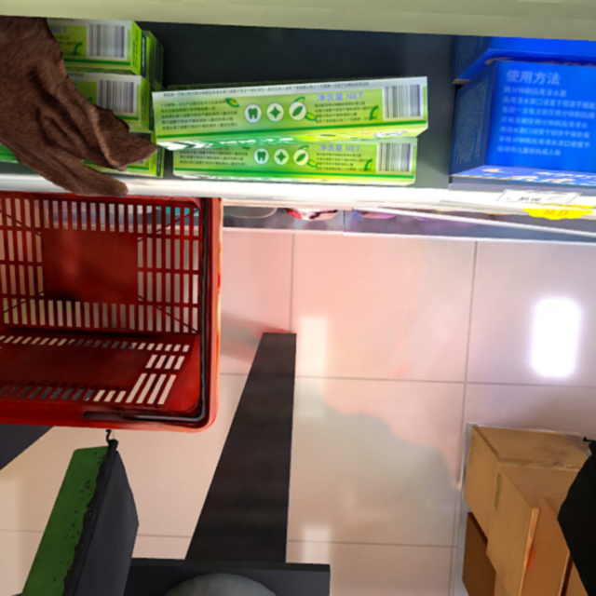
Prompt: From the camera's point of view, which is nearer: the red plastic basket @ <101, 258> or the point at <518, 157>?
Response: point at <518, 157>

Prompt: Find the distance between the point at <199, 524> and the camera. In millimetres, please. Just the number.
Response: 713

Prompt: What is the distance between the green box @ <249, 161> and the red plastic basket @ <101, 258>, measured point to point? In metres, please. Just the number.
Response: 0.568

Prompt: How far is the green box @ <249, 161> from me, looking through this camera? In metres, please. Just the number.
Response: 0.439

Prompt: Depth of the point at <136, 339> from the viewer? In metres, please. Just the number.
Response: 0.949

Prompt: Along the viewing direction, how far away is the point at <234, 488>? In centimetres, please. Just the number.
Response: 81.1

